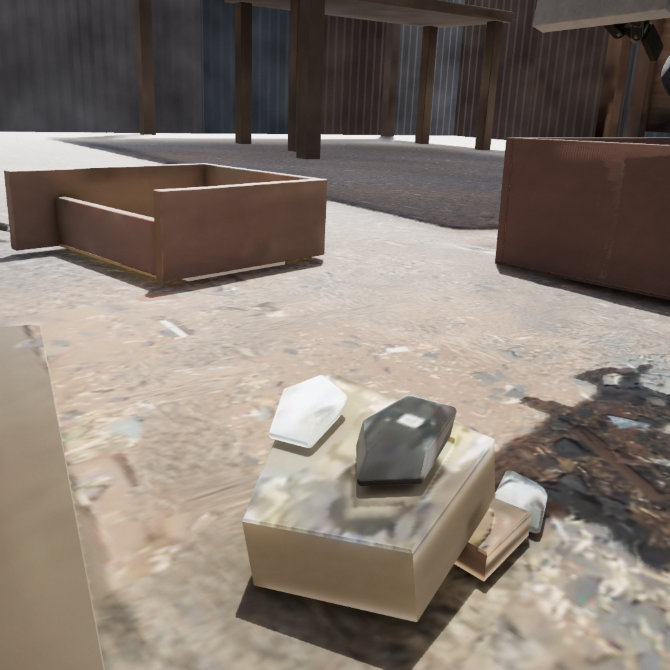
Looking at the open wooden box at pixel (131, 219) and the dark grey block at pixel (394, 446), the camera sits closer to the dark grey block.
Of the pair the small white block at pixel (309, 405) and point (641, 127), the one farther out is point (641, 127).
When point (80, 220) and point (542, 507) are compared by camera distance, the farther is point (80, 220).
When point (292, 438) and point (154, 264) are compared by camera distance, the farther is point (154, 264).
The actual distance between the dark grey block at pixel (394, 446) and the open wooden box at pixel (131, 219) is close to 762 millimetres.
